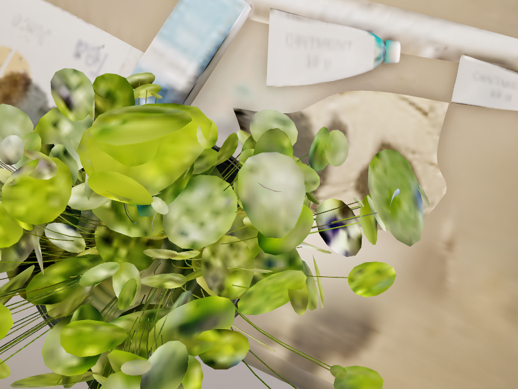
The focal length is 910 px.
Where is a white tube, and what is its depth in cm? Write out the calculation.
Position in the image: (473, 75)
Opposite edges: (506, 109), (514, 70)
Span in pixels = √((514 − 506)² + (109 − 70)²) = 40 px
Real span ≈ 3.0 cm
Depth = focal length × real span ÷ span in pixels = 910 × 3.0 ÷ 40 = 68.2 cm
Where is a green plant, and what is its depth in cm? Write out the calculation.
Position in the image: (150, 272)
Opposite edges: (7, 277), (395, 277)
Span in pixels = 395 − 7 = 388 px
Real span ≈ 23.0 cm
Depth = focal length × real span ÷ span in pixels = 910 × 23.0 ÷ 388 = 53.9 cm
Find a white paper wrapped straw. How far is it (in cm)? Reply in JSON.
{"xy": [320, 4], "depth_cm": 68.3}
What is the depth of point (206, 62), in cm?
64.4
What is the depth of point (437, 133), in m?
0.663
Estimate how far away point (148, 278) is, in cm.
50.1
